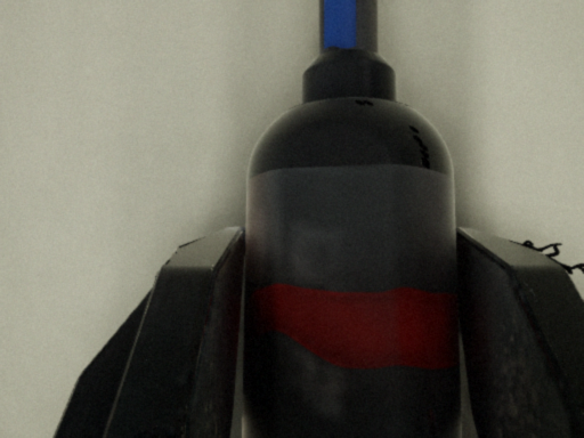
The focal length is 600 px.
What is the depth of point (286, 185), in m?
0.087
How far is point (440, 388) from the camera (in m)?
0.084
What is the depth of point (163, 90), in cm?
12.9
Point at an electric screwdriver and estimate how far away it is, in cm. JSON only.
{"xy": [380, 356], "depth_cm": 8.1}
